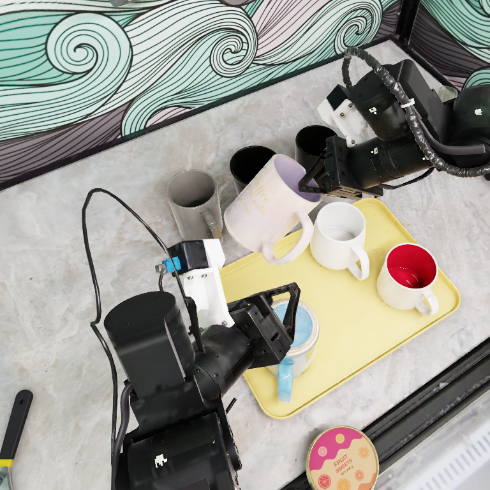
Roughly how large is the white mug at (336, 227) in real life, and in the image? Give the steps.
Actual size: about 11.4 cm
Edge pixels: (334, 202), (341, 269)
Size in pixels = sqrt((341 - 334)^2 + (269 - 202)^2) = 67 px
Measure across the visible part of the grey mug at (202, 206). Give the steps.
Actual size: about 7.6 cm
Edge pixels: (172, 210), (219, 204)
Size in pixels = sqrt((219 - 172)^2 + (210 - 204)^2) = 47 px
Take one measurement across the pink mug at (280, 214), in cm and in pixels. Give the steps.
Actual size: about 11.4 cm
Edge pixels: (247, 185), (310, 240)
Size in pixels = sqrt((310 - 247)^2 + (240 - 185)^2) = 84 px
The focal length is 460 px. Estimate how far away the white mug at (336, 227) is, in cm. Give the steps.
Distance from the camera = focal length * actual size / size in pixels = 460 * 11.4 / 67 = 78.3 cm
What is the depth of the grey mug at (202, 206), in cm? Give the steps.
Distance from the camera = focal length * actual size / size in pixels = 460 * 7.6 / 47 = 74.4 cm
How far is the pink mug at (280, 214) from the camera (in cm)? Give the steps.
Distance from the camera = focal length * actual size / size in pixels = 460 * 11.4 / 84 = 62.4 cm
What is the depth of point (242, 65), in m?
1.021
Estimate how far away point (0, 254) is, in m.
0.788
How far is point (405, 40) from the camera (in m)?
1.178
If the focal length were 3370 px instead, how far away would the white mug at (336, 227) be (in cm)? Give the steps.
Distance from the camera = focal length * actual size / size in pixels = 3370 * 11.4 / 67 = 573.4 cm
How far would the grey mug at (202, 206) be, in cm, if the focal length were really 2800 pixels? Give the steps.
Distance from the camera = focal length * actual size / size in pixels = 2800 * 7.6 / 47 = 452.8 cm
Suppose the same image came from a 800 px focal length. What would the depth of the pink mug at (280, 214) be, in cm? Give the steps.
Distance from the camera = focal length * actual size / size in pixels = 800 * 11.4 / 84 = 108.6 cm
